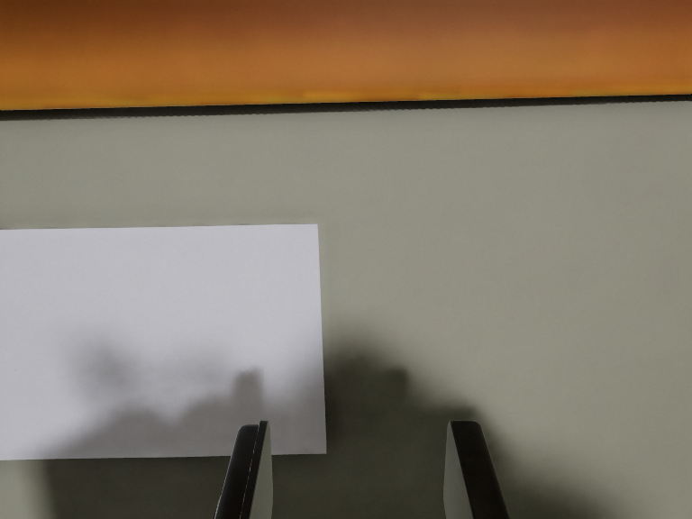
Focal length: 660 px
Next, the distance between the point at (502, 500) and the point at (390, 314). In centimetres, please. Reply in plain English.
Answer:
The 3D distance between the point at (502, 500) and the point at (390, 314) comes to 7.8 centimetres.
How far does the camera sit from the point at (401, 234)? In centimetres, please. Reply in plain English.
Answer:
The range from the camera to the point at (401, 234) is 17.4 centimetres.
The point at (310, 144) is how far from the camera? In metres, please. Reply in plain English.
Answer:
The depth of the point at (310, 144) is 0.166 metres.
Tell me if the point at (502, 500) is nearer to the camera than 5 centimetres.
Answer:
No
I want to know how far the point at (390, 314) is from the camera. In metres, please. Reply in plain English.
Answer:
Seen from the camera, the point at (390, 314) lies at a depth of 0.182 metres.
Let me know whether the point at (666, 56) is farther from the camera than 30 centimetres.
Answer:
No
